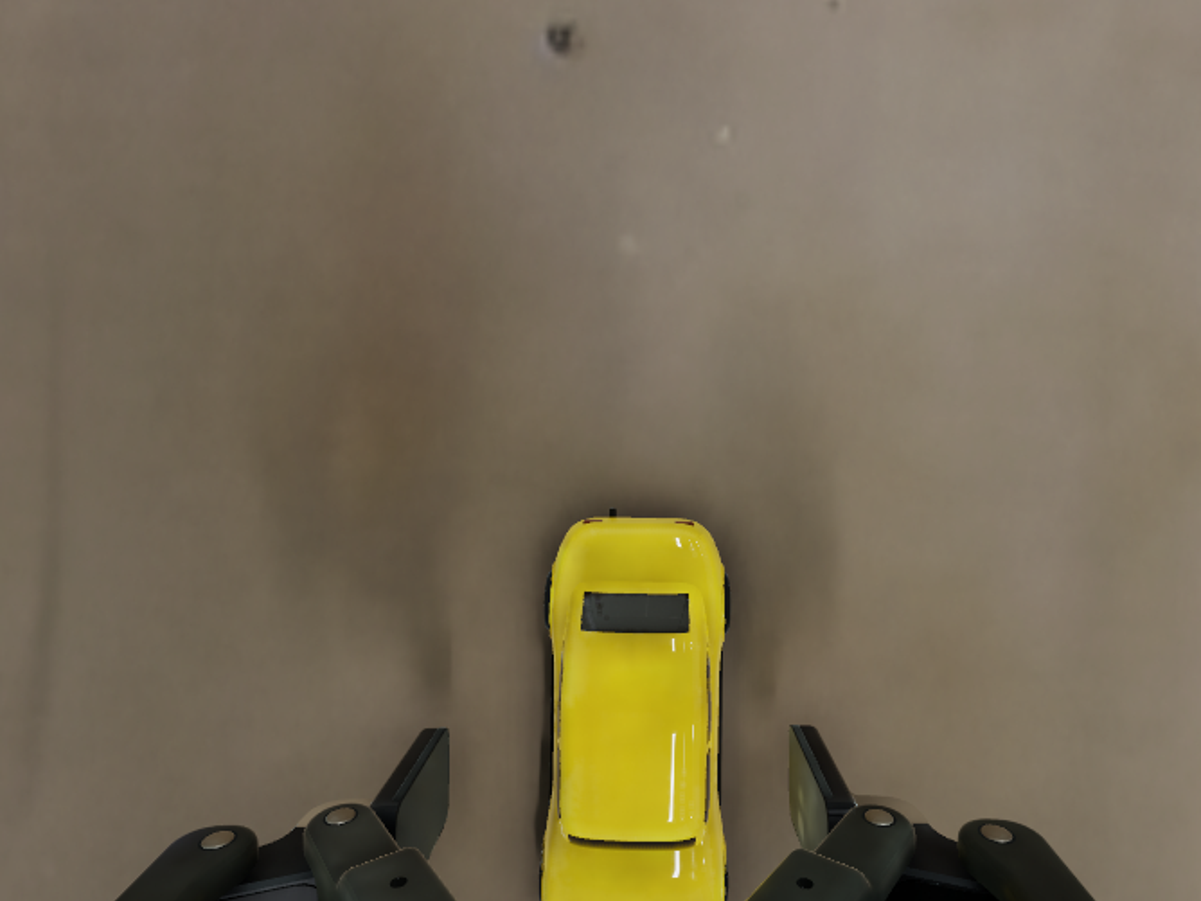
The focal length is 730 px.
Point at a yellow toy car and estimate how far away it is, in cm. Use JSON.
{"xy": [642, 777], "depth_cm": 16.0}
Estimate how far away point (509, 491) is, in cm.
19.9
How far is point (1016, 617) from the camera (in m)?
0.195
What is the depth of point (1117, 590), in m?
0.195
